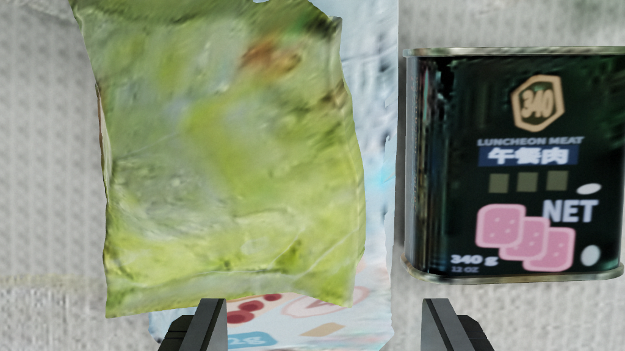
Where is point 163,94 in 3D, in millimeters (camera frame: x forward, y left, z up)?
(222, 47, 26)

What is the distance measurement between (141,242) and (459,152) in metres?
0.122

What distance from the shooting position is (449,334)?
0.176 m

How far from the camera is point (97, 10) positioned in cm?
22.8

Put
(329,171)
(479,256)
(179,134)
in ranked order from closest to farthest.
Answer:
(179,134) → (329,171) → (479,256)

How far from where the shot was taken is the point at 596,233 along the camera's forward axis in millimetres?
278

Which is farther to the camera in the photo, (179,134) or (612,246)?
(612,246)

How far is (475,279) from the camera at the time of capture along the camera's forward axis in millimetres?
275

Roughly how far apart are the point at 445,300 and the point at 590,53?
0.126 m

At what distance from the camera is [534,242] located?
10.87 inches

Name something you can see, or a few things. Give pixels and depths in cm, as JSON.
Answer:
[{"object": "black luncheon meat tin", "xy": [498, 145], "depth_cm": 26.9}, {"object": "yellow green snack bag", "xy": [208, 127], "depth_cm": 22.3}]

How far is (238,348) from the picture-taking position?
28.7 centimetres

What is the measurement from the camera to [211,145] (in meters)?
0.225

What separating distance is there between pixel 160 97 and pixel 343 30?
0.081 meters

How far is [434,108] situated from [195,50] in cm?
9.6

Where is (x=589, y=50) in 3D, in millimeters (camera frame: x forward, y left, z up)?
(264, -105, 47)

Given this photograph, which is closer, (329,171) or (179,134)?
(179,134)

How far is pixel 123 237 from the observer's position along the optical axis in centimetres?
23.8
